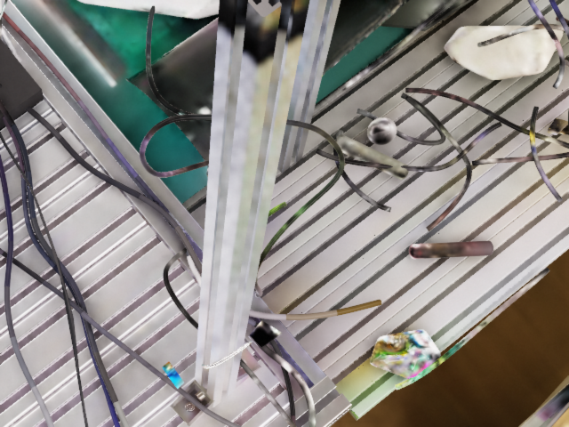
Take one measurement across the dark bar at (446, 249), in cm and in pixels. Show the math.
Actual size ≈ 9.0 cm
Opposite edges: (409, 251), (493, 247)
Size in the image = √((493 - 409)² + (251 - 247)²) = 84 px
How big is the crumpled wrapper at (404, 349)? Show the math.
Actual size ≈ 6.4 cm
Opposite edges: (377, 340), (434, 361)
Size in the image = √((434 - 377)² + (361 - 340)²) = 61 px
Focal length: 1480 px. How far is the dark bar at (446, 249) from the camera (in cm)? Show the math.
Distance from the camera = focal length · actual size / size in the image = 1480 · 9.0 / 84 = 158.6 cm
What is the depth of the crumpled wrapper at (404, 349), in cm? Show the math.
Distance from the camera = focal length · actual size / size in the image = 1480 · 6.4 / 61 = 155.3 cm
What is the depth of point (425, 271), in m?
1.593
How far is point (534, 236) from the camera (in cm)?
160.4
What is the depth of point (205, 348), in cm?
130.0
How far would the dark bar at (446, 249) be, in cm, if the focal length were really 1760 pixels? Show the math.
Distance from the camera = focal length · actual size / size in the image = 1760 · 9.0 / 84 = 188.6 cm
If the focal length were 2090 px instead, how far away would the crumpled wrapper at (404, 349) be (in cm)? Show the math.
Distance from the camera = focal length · actual size / size in the image = 2090 · 6.4 / 61 = 219.3 cm
